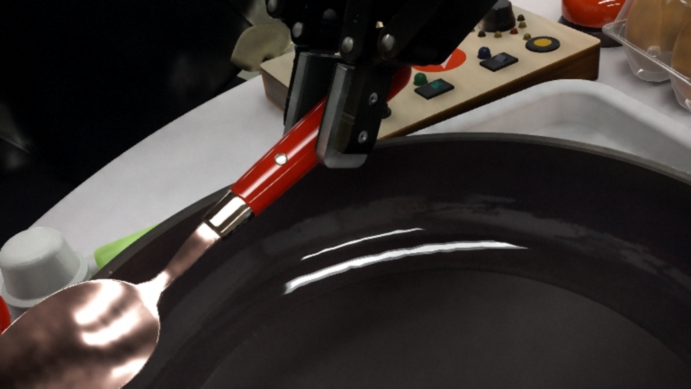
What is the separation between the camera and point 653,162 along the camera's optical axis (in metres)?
0.345

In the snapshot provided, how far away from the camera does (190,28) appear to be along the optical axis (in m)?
1.056

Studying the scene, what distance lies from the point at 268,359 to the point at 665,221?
0.619 feet

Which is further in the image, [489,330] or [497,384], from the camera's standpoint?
[489,330]

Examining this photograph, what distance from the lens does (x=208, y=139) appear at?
54.4 cm

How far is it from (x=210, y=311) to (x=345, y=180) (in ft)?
0.305

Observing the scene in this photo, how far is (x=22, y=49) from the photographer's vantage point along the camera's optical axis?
102.3cm

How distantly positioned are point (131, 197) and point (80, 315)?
0.790 ft

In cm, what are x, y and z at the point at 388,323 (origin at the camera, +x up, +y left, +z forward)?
(-6.0, -2.0, 36.1)

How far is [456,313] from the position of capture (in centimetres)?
36.1

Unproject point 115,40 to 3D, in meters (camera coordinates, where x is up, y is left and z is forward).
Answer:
(0.210, 0.313, 1.052)

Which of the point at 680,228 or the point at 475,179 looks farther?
the point at 475,179

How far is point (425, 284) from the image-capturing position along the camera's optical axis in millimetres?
380

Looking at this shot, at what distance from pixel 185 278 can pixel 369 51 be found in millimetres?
157

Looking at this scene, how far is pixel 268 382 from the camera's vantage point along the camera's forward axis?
1.120ft

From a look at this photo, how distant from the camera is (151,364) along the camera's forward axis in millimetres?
343

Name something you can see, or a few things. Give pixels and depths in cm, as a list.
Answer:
- red-handled spoon [94,317]: 26.4 cm

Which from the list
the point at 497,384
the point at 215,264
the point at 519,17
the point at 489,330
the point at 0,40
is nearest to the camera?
the point at 497,384
